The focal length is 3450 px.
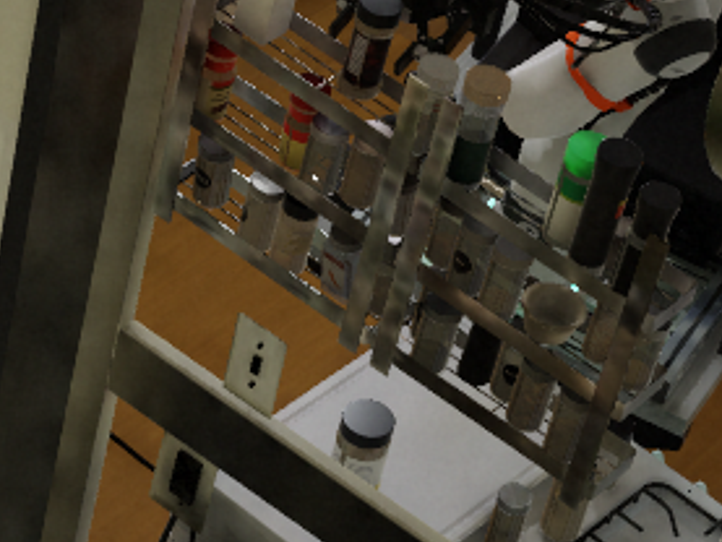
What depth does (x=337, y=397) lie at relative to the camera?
4.382 meters

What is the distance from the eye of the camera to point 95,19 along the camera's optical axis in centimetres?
370.6

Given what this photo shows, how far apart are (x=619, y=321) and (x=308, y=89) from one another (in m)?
0.428

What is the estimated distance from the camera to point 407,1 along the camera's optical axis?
3.710 meters

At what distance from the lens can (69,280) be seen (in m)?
4.002

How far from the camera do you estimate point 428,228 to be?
144.46 inches

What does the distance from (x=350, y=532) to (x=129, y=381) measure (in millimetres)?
338

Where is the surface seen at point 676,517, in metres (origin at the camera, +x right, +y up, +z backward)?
(0.405, -0.316, -4.426)

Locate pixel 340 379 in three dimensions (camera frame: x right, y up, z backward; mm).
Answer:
(-27, -138, -4407)

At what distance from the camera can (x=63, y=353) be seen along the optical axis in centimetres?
409.9

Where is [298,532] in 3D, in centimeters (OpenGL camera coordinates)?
(-7.5, -31.2, -411.6)

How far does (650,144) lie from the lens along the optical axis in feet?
15.675

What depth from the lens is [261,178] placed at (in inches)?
150.97

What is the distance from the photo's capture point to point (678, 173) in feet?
15.523

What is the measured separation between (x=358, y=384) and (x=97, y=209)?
1.895 ft
